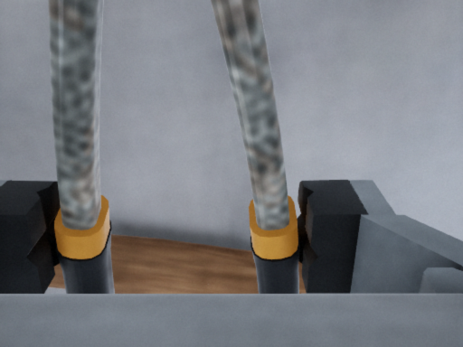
Gripper aimed at the point at 301,290, within 36 mm? Yes or no?
No
If you want to line up with the point at 138,237, is it a left or a right move?
Left, no doubt.
How much approach distance remains between the fingertips and the point at 301,290?
57 mm ahead.
What's the left-right, up-down, front-back correction to get the jaws on the point at 231,287?
11 mm to the right, 66 mm down and 55 mm forward to get there.
What forward advance puts the fingertips level with the point at 138,237?
69 mm forward.
